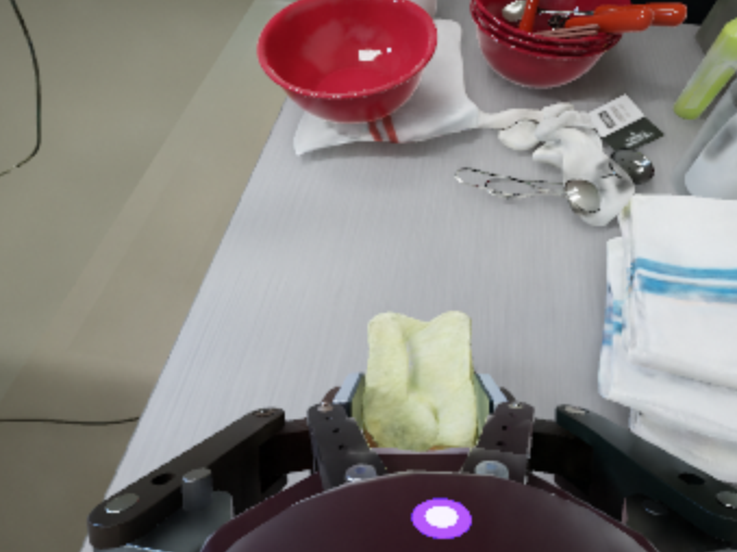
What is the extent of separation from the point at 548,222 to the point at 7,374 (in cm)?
159.9

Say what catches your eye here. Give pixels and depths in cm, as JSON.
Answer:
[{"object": "red bowl", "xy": [364, 57], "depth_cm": 45.1}, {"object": "folded blue striped towels", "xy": [727, 268], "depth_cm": 25.1}, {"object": "white container", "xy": [729, 159], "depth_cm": 29.2}]

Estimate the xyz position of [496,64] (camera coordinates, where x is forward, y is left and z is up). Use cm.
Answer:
(42.5, -14.2, 22.4)

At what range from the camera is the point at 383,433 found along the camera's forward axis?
0.518ft

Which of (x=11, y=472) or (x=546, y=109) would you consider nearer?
(x=546, y=109)

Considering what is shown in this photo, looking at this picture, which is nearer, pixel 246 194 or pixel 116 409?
pixel 246 194

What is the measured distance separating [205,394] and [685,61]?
63.3 centimetres

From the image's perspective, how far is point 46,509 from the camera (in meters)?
1.093

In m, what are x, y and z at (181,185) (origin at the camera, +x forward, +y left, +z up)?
(1.678, 0.711, 0.342)

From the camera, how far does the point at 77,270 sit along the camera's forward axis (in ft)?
4.905

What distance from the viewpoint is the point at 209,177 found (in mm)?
1696

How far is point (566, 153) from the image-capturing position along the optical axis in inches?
14.04

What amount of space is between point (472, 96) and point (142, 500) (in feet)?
1.512

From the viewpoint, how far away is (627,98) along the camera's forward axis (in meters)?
0.417

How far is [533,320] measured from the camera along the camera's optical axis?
29.5 centimetres

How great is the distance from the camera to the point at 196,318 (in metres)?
0.317

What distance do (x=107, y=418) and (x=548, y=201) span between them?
1333mm

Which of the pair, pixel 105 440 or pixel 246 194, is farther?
pixel 105 440
